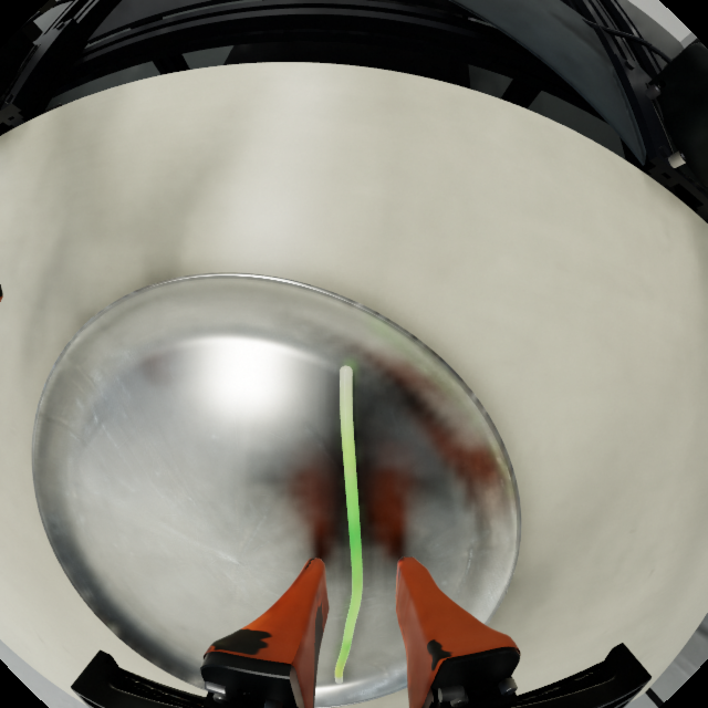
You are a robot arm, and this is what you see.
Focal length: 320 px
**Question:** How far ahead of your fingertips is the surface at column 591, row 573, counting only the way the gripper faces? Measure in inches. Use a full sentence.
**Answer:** To be level with the surface at column 591, row 573, the gripper must still advance 0.6 in.

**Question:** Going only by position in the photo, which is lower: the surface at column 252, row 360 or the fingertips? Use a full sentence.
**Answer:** In the photo, the fingertips appear lower than the surface at column 252, row 360.

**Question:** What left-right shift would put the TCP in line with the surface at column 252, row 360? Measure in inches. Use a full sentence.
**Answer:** Seen from the wrist camera, the surface at column 252, row 360 is offset from the fingertips by 1.7 in left.

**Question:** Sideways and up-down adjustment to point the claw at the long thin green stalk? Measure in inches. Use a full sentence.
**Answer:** Getting the TCP in line with the long thin green stalk takes 0.2 in left and 3.5 in up.

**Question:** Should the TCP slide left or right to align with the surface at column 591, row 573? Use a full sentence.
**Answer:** The surface at column 591, row 573 is positioned to the gripper's right.

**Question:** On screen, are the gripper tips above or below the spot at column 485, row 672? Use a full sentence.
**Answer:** In the camera image, the gripper tips are above the spot at column 485, row 672.

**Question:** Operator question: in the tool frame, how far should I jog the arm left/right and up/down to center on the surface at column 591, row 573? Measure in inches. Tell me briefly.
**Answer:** Move the gripper 6.0 in right and 1.8 in down.

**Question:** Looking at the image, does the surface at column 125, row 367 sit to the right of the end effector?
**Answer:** no

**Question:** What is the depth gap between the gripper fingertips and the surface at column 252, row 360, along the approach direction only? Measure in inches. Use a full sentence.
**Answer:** Moving straight along its axis, the tool tip reaches the level of the surface at column 252, row 360 after 0.4 in.

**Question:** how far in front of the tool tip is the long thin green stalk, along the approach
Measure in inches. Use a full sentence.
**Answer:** Measured along the approach axis, the fingertips are short of the long thin green stalk by 0.2 in.

